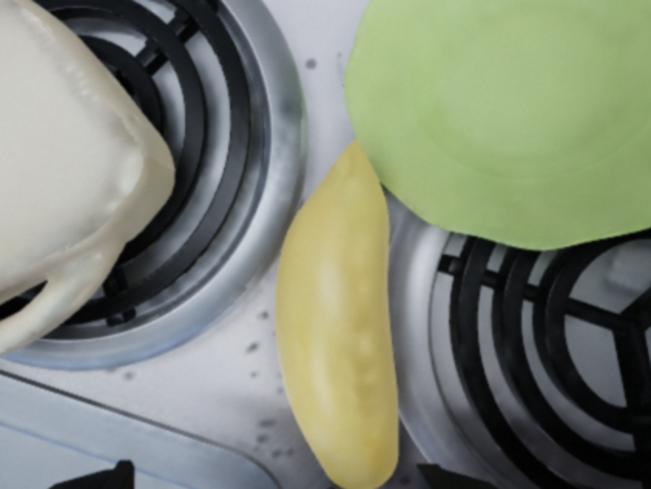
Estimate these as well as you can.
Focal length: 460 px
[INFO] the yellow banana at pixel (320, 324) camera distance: 11.1cm
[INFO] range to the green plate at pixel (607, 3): 12.9cm
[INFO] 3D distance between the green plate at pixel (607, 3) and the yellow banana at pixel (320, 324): 11.3cm
